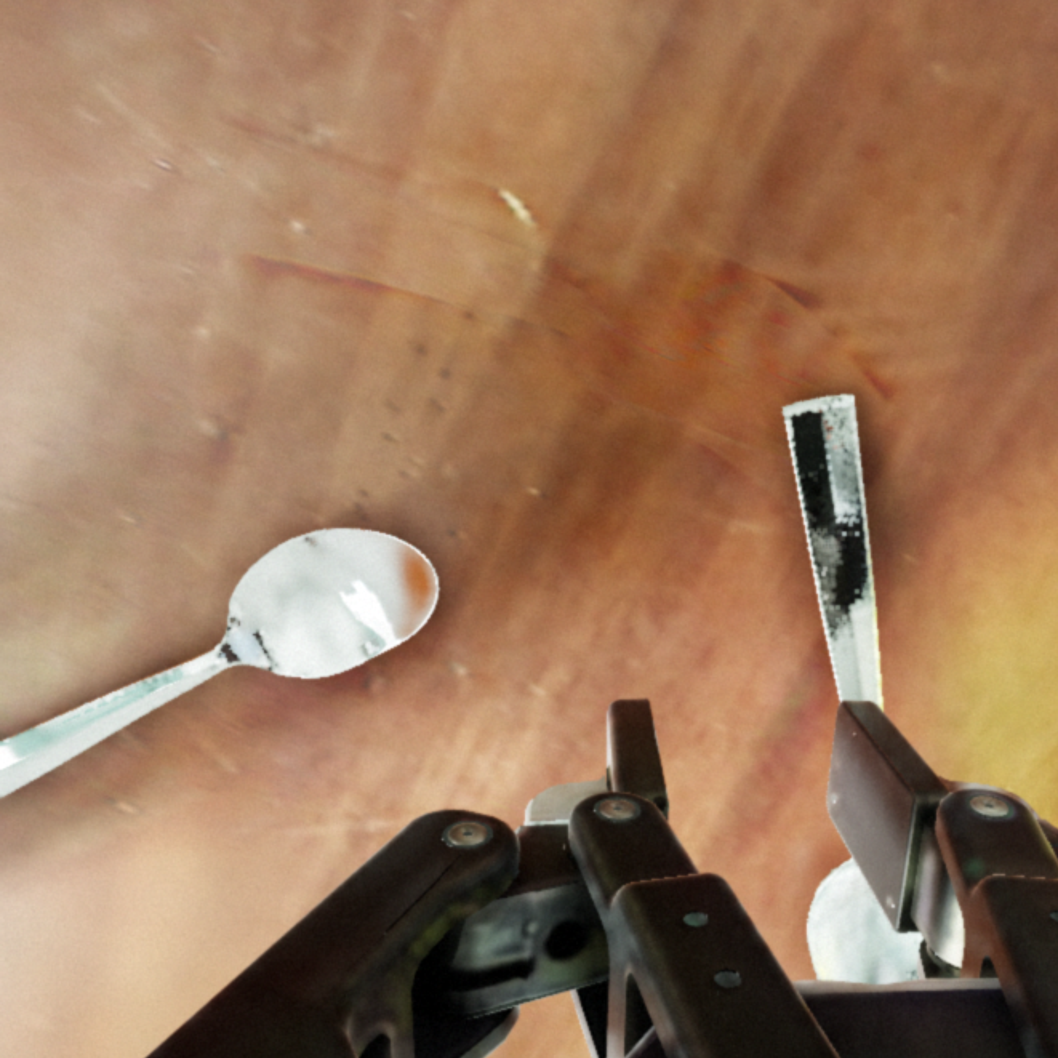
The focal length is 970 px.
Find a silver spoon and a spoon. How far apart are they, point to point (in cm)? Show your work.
Silver spoon: pixel (831, 436), depth: about 20.1 cm
Spoon: pixel (324, 633), depth: about 21.2 cm
Offset in the image plane: about 11.6 cm
Depth offset = 21.2 - 20.1 = 1.1 cm
Distance = sqrt(offset in the image plane^2 + depth offset^2) = sqrt(11.6^2 + 1.1^2) = 11.7 cm
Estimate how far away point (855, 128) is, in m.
0.19
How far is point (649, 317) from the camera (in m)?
0.20
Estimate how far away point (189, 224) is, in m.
0.19
